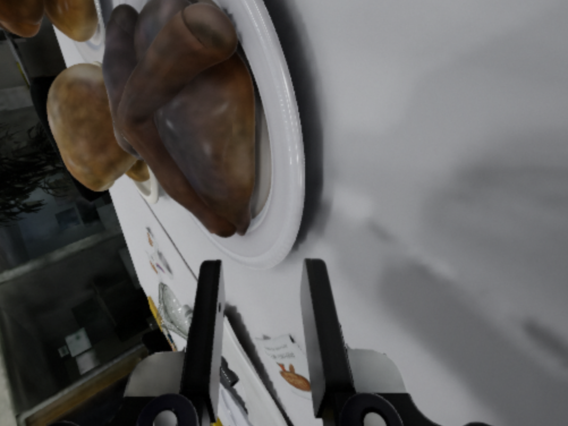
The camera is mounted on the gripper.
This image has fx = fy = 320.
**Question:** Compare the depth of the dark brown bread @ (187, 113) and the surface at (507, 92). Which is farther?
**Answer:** the dark brown bread @ (187, 113)

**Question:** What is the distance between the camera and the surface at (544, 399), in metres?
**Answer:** about 0.098 metres

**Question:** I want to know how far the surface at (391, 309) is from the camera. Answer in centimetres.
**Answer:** about 13.1 centimetres

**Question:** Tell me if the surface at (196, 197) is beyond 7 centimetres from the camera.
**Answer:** yes

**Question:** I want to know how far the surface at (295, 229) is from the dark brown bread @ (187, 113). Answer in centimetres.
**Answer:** about 7.0 centimetres

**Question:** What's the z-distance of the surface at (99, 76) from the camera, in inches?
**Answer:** about 9.3 inches

